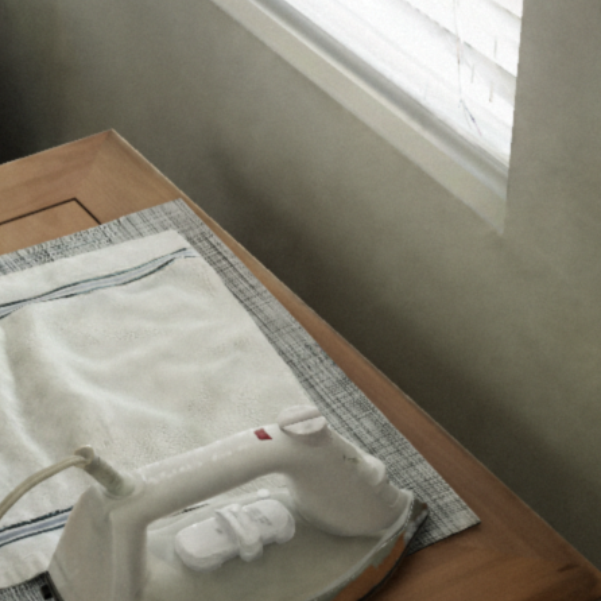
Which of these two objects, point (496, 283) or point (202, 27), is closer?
point (496, 283)

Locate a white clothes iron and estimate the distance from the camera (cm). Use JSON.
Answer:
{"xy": [107, 562], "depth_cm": 115.1}

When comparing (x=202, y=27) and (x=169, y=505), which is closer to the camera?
(x=169, y=505)

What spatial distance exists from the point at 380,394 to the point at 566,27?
314 mm

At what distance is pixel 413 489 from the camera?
133.6 cm

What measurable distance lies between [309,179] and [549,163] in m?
0.340

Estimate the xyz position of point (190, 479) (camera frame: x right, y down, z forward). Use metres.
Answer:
(-0.065, 0.105, 1.162)

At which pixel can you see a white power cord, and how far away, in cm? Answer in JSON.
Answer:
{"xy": [78, 458], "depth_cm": 111.8}

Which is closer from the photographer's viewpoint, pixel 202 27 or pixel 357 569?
pixel 357 569

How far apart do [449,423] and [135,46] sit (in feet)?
1.675

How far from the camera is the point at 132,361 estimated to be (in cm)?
143.5

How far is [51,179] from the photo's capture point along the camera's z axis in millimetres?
1644

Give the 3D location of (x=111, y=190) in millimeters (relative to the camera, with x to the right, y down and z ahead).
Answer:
(-156, -91, 1632)

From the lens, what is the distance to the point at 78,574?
1182mm

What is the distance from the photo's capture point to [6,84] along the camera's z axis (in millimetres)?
2151

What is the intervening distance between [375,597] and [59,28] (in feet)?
2.934

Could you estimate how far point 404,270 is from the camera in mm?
1529

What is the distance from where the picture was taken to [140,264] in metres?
1.535

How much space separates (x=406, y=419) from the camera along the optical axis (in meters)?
1.400
